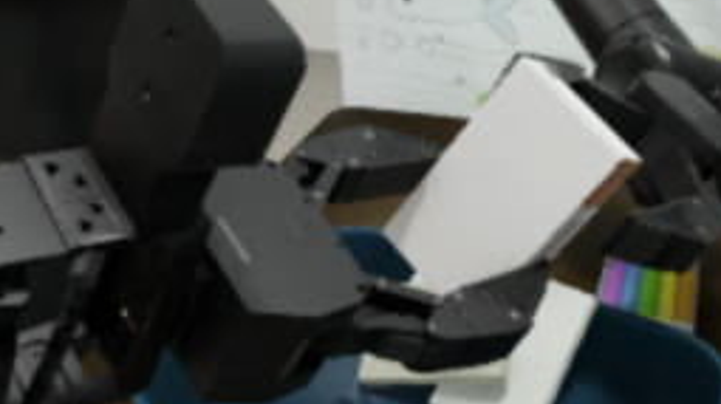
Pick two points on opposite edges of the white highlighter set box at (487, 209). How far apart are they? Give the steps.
Real size: about 12.5 cm
Endpoints: (423, 279), (586, 104)
Size in the image = sqrt((586 - 423)^2 + (279 - 104)^2) = 239 px
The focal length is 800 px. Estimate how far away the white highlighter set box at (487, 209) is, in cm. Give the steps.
Distance = focal length * real size / size in the image = 800 * 12.5 / 239 = 41.8 cm
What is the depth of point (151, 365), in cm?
29.7
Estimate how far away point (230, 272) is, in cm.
27.3
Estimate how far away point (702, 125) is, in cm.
48.6
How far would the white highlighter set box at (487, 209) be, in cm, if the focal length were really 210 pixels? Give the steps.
Distance = focal length * real size / size in the image = 210 * 12.5 / 239 = 11.0 cm
